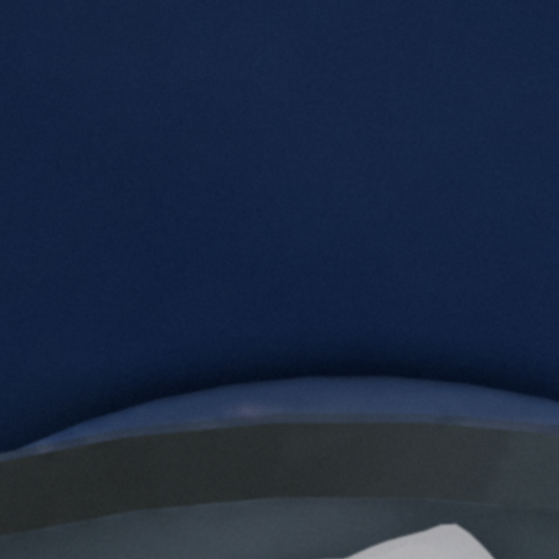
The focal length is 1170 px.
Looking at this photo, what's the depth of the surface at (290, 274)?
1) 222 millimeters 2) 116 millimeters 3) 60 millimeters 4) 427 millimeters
2
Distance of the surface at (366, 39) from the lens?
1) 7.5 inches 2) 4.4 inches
2
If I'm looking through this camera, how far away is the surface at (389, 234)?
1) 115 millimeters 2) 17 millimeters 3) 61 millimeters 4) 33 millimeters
1
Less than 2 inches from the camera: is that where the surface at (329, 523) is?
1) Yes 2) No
2
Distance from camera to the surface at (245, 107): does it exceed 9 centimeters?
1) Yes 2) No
1
